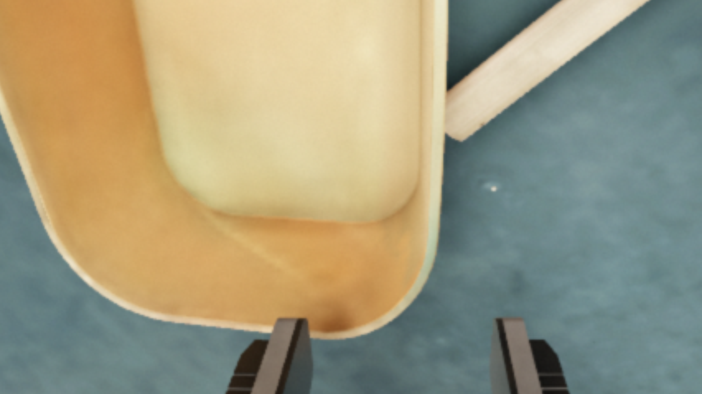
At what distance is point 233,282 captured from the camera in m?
0.19

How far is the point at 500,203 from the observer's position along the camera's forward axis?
198 mm

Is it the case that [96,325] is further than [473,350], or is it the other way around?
[96,325]

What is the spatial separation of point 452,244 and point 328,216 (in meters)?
0.05

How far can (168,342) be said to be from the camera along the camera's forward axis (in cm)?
27.9

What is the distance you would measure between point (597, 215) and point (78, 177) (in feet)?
0.56

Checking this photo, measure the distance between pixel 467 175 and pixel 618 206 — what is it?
0.05m

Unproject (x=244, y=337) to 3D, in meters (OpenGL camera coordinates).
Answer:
(-0.047, -0.063, -0.265)

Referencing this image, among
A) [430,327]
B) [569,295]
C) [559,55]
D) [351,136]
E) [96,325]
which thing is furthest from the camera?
[96,325]

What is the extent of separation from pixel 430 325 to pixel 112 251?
12.3 centimetres

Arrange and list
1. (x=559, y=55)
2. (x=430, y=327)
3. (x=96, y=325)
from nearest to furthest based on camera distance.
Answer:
(x=559, y=55) → (x=430, y=327) → (x=96, y=325)

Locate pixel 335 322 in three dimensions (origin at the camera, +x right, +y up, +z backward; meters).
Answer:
(-0.004, -0.038, -0.174)

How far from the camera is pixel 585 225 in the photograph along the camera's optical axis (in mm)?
193

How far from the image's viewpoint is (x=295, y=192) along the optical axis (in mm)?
206

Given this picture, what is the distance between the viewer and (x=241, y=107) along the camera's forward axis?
195 mm

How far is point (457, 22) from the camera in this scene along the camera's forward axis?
0.562 feet

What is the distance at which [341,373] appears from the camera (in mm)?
261

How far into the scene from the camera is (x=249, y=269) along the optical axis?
0.642ft

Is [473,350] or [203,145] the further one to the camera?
[473,350]

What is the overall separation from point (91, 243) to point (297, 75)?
0.271 ft

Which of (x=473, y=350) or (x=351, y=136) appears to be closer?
(x=351, y=136)

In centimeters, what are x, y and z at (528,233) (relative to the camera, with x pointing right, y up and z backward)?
(6.5, -1.3, -20.1)

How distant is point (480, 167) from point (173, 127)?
0.11m
